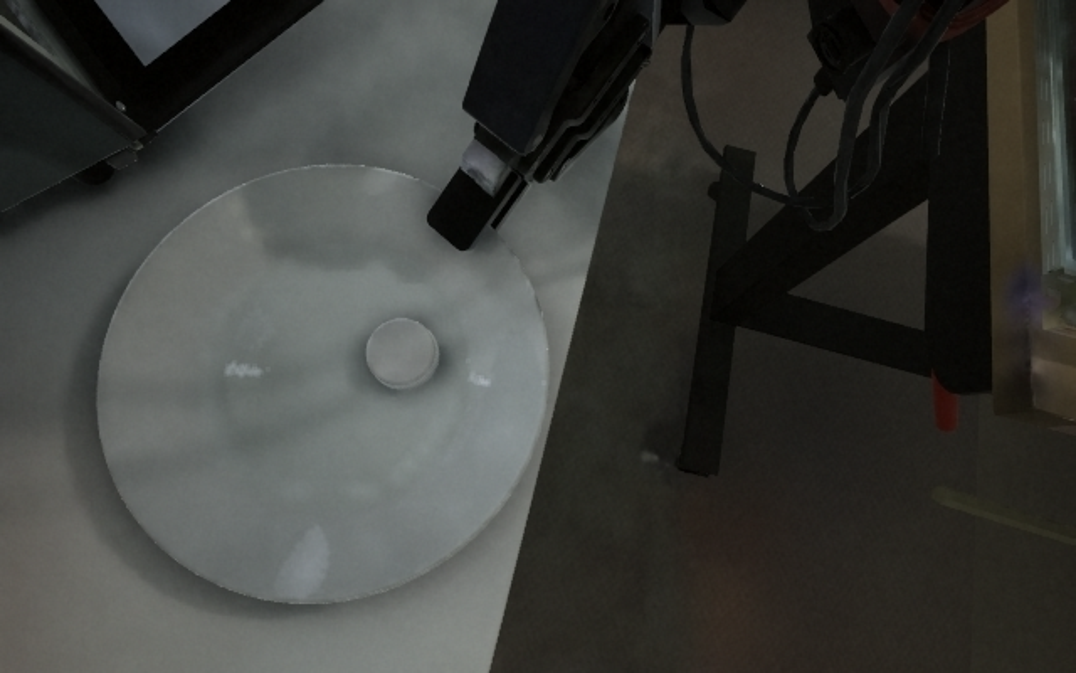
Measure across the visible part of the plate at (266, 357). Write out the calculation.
Real span ≈ 17.0 cm
Edge pixels: (149, 255), (495, 515)
Apparent span = √((495 - 149)² + (515 - 255)²) = 433 px
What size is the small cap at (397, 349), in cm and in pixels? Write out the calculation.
Real span ≈ 2.9 cm
Edge pixels: (376, 328), (428, 380)
Apparent span = √((428 - 376)² + (380 - 328)²) = 74 px
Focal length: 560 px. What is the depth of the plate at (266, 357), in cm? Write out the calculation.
Depth = focal length · real span / apparent span = 560 · 17.0 / 433 = 22.0 cm
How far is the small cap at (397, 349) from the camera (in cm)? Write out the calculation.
Depth = focal length · real span / apparent span = 560 · 2.9 / 74 = 21.9 cm
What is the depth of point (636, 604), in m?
0.934
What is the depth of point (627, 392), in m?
1.027
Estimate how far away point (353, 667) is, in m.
0.215
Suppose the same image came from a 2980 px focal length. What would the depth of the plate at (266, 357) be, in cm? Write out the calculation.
Depth = focal length · real span / apparent span = 2980 · 17.0 / 433 = 117.0 cm
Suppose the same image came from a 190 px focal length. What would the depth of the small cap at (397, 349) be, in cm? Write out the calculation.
Depth = focal length · real span / apparent span = 190 · 2.9 / 74 = 7.4 cm
